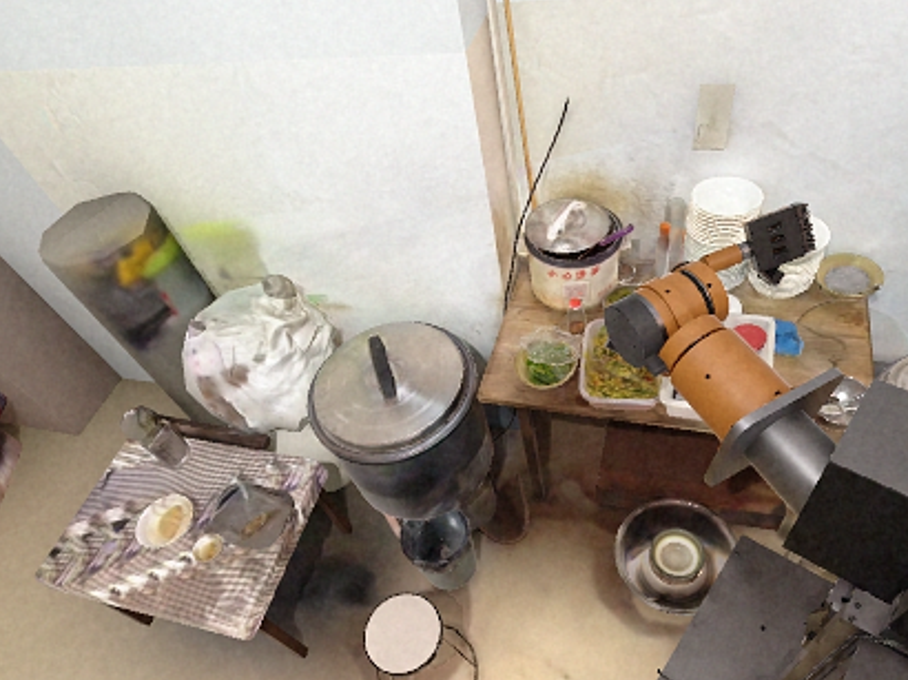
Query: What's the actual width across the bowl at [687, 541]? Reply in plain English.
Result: Something like 0.5 ft.
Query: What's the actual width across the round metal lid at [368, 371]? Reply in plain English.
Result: Something like 1.4 ft.
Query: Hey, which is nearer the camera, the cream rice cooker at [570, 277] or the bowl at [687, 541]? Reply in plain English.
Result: The cream rice cooker is the nearer one.
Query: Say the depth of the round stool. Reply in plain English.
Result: The depth is 5.6 ft.
